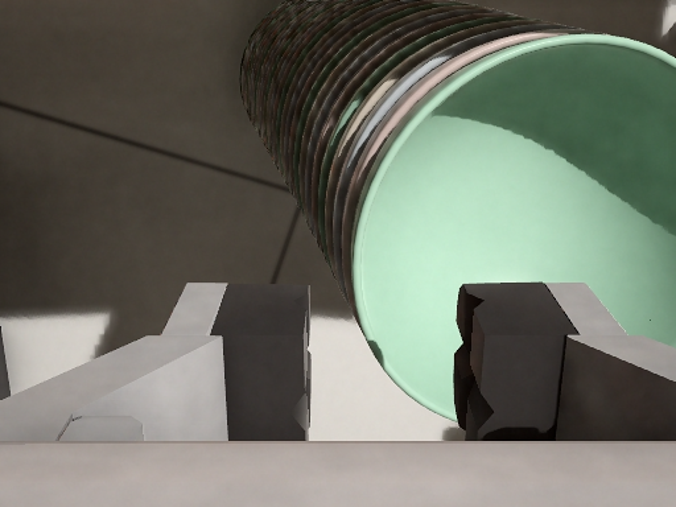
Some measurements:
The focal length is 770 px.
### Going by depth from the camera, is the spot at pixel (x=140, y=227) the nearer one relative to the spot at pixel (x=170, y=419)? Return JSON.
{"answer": false}

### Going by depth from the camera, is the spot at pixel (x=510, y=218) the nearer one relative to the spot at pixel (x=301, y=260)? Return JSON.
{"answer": true}

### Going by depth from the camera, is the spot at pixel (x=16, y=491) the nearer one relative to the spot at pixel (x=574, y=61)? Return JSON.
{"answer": true}

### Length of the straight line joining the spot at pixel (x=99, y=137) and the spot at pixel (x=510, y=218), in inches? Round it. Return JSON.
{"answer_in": 10}

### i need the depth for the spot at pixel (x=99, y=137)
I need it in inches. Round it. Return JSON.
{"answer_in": 14}

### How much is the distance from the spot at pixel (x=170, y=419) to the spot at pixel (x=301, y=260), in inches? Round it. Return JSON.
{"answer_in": 13}

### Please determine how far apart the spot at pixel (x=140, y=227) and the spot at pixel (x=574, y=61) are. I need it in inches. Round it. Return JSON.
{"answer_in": 11}

